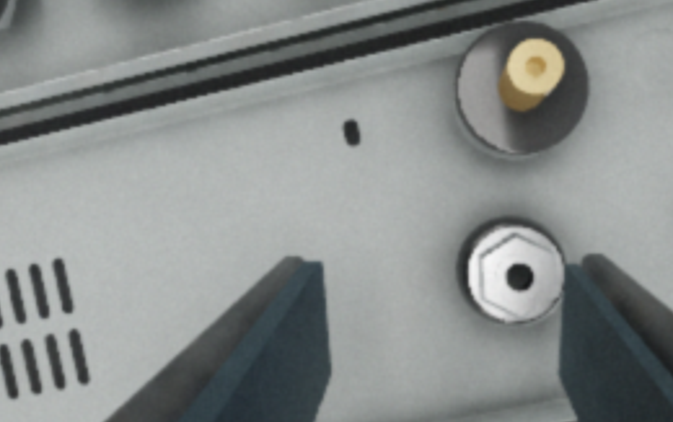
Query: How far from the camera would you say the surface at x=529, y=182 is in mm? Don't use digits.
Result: One hundred nineteen millimetres
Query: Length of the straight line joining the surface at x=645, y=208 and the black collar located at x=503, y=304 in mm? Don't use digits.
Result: Forty-nine millimetres
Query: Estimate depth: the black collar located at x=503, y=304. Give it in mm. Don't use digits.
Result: One hundred seven millimetres
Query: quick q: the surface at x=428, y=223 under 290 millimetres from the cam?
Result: Yes
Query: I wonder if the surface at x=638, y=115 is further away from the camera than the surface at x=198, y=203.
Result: No
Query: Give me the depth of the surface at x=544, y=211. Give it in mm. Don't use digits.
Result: One hundred eighteen millimetres
